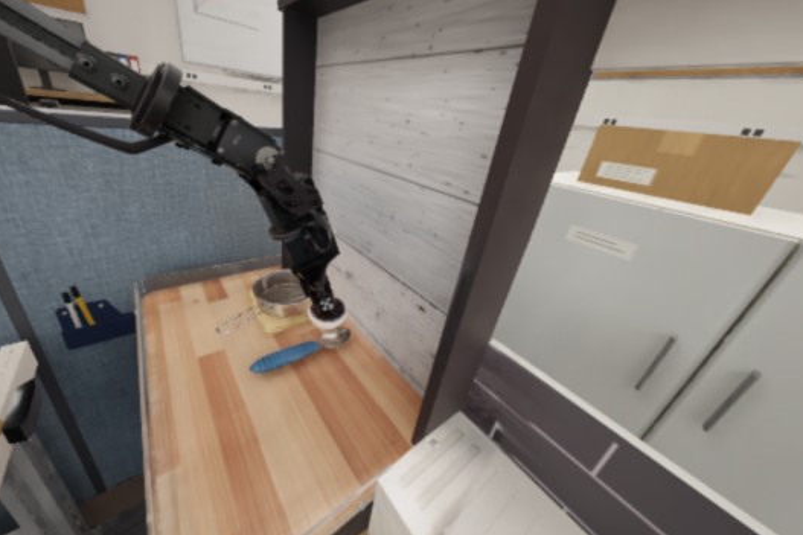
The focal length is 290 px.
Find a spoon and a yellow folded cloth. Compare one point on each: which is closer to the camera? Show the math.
Spoon: at (290, 355), depth ~ 35.2 cm
Yellow folded cloth: at (275, 326), depth ~ 40.2 cm
Depths: 35.2 < 40.2
Closer to the camera: spoon
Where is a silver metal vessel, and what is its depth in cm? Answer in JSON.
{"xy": [282, 291], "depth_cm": 47.8}
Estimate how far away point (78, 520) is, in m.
0.478
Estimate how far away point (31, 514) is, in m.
0.404
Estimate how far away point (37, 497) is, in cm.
39.9
